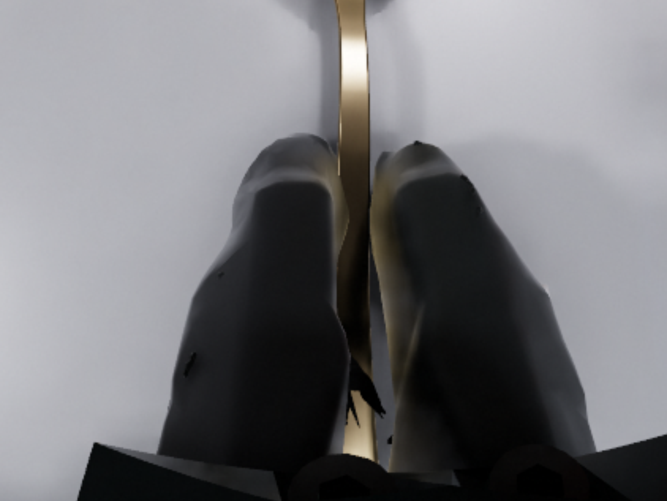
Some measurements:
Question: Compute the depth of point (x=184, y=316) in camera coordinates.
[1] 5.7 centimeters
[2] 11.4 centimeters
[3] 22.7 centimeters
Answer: 2

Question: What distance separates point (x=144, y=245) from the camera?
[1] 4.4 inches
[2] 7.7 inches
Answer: 1

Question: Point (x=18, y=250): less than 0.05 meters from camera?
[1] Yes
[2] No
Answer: 2

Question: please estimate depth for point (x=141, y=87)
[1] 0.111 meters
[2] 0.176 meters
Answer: 1

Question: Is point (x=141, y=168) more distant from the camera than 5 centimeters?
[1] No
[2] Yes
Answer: 2

